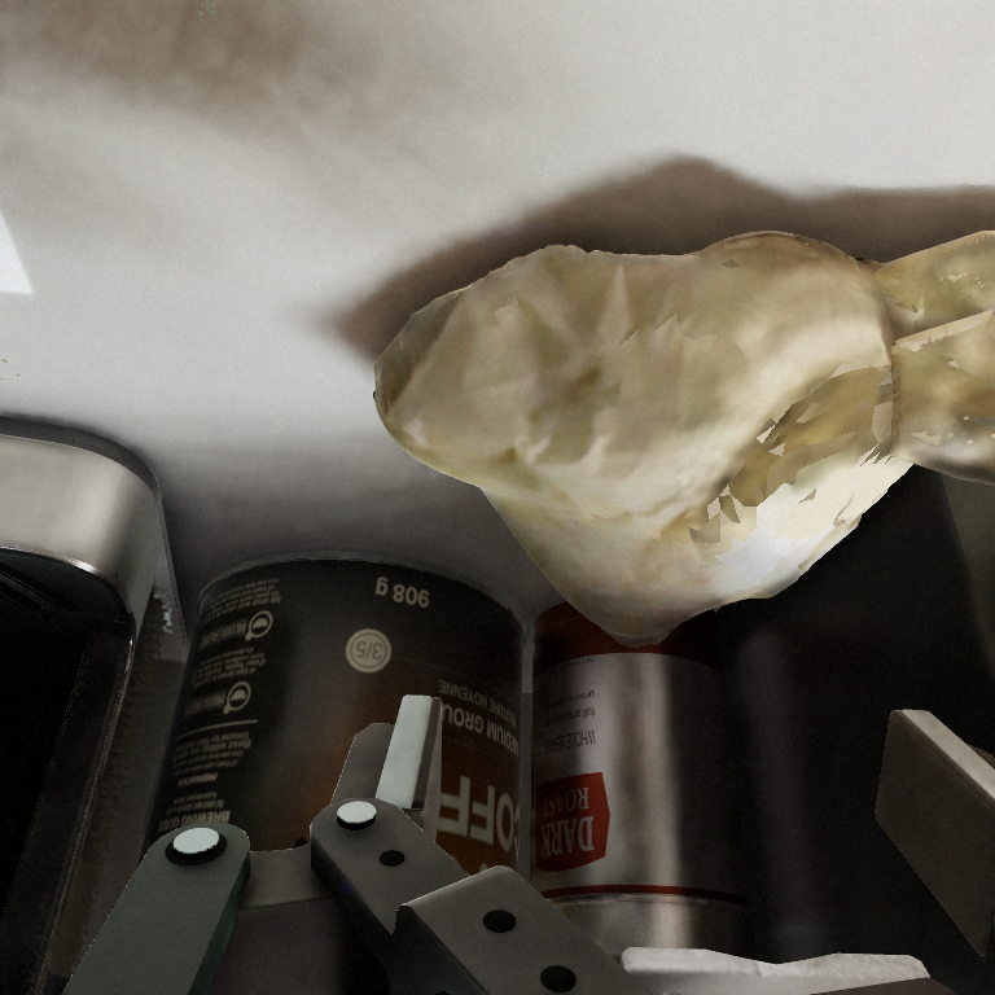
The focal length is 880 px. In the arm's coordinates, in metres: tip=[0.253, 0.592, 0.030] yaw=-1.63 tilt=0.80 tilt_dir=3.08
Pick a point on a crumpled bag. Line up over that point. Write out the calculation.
Crumpled bag: at (768, 407)
Going straight down, the gripper lands at: (635, 454)
Error right in the picture ≈ 0.026 m
Error up in the picture ≈ 0.014 m
Picture right, in the arm's axes = (cos(yaw), sin(yaw)) = (cos(-1.63), sin(-1.63)) = (-0.059, -0.998)
Picture up, in the arm's axes = (-sin(yaw), cos(yaw)) = (0.998, -0.059)
Move = error right × picture right + error up × picture up = 0.026 × (-0.059, -0.998) + 0.014 × (0.998, -0.059) = (0.012, -0.027) m
New position = tip + move = (0.253, 0.592) + (0.012, -0.027) = (0.265, 0.565) m
Length of the move = √(0.012² + (-0.027)²) = 0.030 m
Already lined up (within 0.02 m)? 0.030 ≥ 0.02, so no
